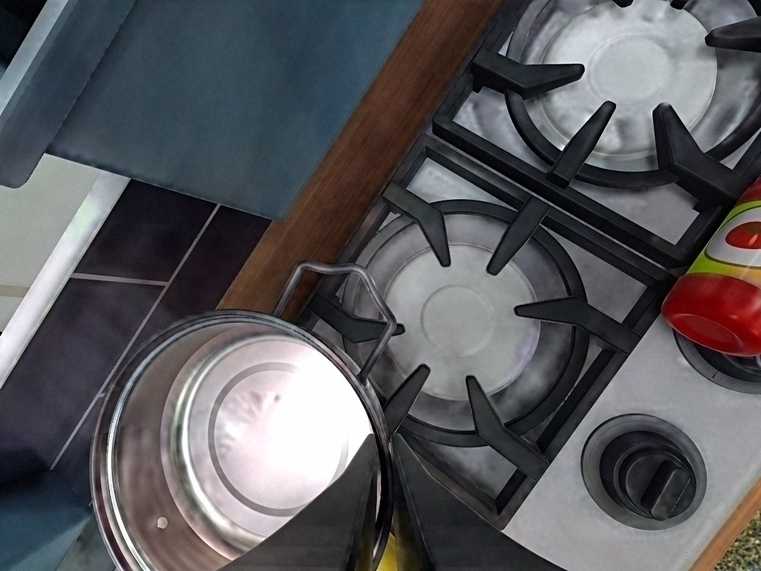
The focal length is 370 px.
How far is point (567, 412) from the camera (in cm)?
16.5
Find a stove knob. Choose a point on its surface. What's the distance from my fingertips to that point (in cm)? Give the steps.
Where the fingertips would meet: at (382, 443), depth ≈ 12.0 cm
Stove knob: at (638, 457), depth ≈ 15.4 cm
Forward = object depth − fingertip depth = 15.4 − 12.0 = 3.4 cm
Right of the fingertips ≈ 10.5 cm
Down from the fingertips ≈ 2.0 cm
Total distance = √(forward² + right² + down²) = √(3.4² + 10.5² + 2.0²) = 11.2 cm
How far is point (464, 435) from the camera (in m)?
0.168
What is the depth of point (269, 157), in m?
0.128
